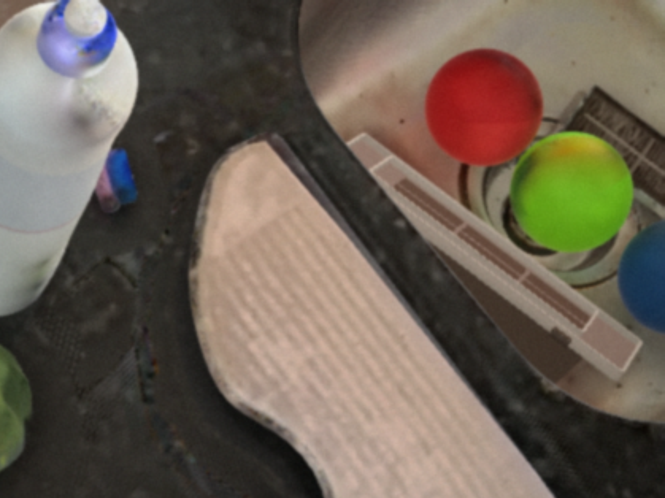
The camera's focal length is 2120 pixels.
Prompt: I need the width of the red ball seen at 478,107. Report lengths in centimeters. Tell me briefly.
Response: About 7.0 centimetres.

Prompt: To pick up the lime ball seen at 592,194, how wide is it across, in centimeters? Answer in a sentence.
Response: It measures about 7.1 centimetres.

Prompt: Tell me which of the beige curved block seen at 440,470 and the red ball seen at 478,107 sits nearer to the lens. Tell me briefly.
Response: The beige curved block, I think.

